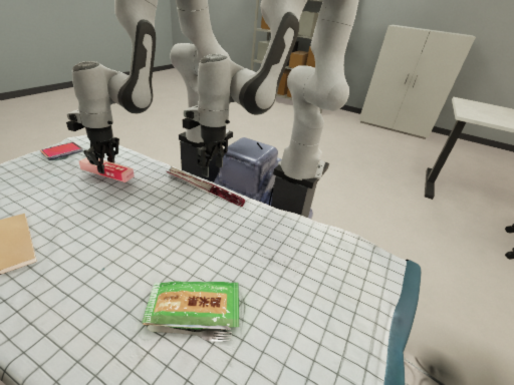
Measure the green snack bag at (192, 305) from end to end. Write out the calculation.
Actual span ≈ 19.6 cm
Endpoints: (147, 304), (238, 306)
Span in pixels = sqrt((238 - 147)^2 + (306 - 304)^2) = 91 px
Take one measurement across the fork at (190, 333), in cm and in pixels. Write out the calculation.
Actual span ≈ 16.7 cm
Endpoints: (147, 329), (228, 337)
Span in pixels = sqrt((228 - 147)^2 + (337 - 329)^2) = 81 px
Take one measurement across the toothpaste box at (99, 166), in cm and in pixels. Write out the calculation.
Actual span ≈ 19.3 cm
Endpoints: (79, 160), (133, 176)
Span in pixels = sqrt((133 - 79)^2 + (176 - 160)^2) = 56 px
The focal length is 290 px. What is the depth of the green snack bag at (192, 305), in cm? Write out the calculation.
Distance = focal length * actual span / span in pixels = 290 * 19.6 / 91 = 62.5 cm
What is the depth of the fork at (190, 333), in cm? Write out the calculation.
Distance = focal length * actual span / span in pixels = 290 * 16.7 / 81 = 59.8 cm
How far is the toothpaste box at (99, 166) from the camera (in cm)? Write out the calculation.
Distance = focal length * actual span / span in pixels = 290 * 19.3 / 56 = 99.9 cm
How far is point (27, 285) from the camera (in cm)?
64.5
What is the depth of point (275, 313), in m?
0.650
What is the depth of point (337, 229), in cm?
92.3
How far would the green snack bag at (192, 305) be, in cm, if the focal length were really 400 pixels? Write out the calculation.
Distance = focal length * actual span / span in pixels = 400 * 19.6 / 91 = 86.2 cm
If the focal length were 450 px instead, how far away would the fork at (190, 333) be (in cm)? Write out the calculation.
Distance = focal length * actual span / span in pixels = 450 * 16.7 / 81 = 92.8 cm
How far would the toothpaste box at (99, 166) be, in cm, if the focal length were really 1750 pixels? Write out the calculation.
Distance = focal length * actual span / span in pixels = 1750 * 19.3 / 56 = 603.1 cm
